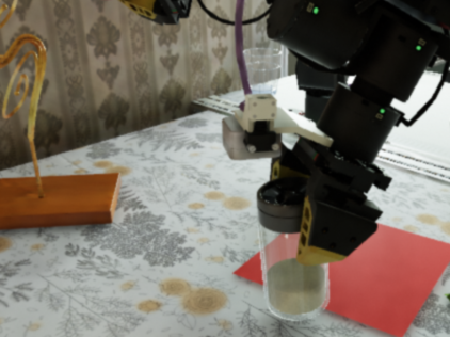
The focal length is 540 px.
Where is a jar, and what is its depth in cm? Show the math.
Position in the image: (289, 285)
Edges: (262, 272), (328, 265)
Span in pixels = √((328 − 262)² + (272 − 265)²) = 66 px
Physical span ≈ 5.9 cm
Distance = focal length × physical span ÷ span in pixels = 540 × 5.9 ÷ 66 = 48.3 cm
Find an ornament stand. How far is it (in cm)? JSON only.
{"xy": [97, 203], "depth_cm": 70.7}
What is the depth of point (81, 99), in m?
0.981
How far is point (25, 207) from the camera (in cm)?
69.4
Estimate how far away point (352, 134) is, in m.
0.424
